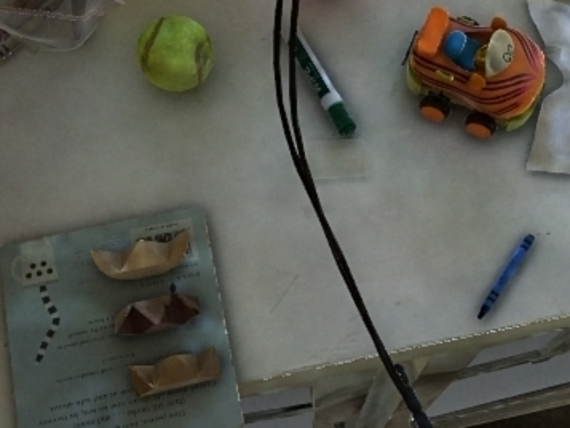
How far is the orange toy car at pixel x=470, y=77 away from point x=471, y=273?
16 centimeters.
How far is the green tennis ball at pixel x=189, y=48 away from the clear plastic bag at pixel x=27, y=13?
12 centimeters.
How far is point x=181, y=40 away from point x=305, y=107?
12 centimeters.
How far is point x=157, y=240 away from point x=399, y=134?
22 centimeters.
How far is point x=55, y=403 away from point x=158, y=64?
28 centimeters.
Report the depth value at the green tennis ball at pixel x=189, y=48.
72 centimeters.
